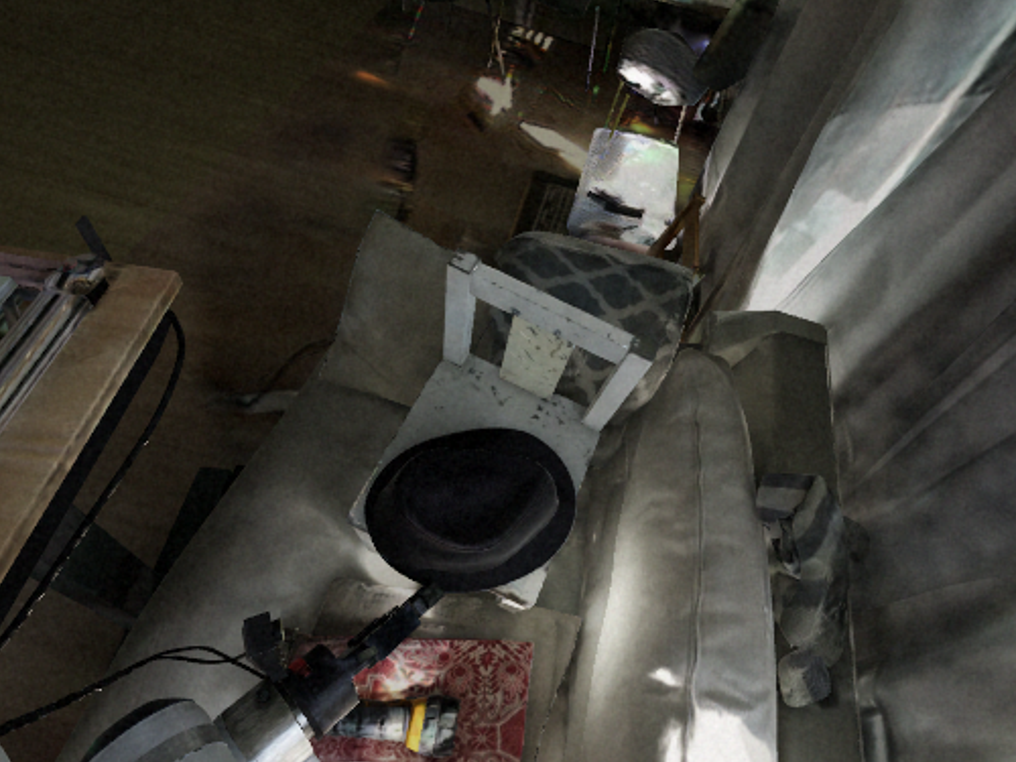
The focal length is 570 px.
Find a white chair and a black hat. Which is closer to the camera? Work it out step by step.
White chair: at (498, 397), depth ~ 84.2 cm
Black hat: at (423, 498), depth ~ 66.3 cm
Comparison: 66.3 < 84.2
Closer: black hat
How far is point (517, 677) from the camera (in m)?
0.812
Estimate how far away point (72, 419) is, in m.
0.652
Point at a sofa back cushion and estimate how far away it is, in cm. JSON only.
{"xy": [693, 647], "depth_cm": 64.9}
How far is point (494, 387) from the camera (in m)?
0.848
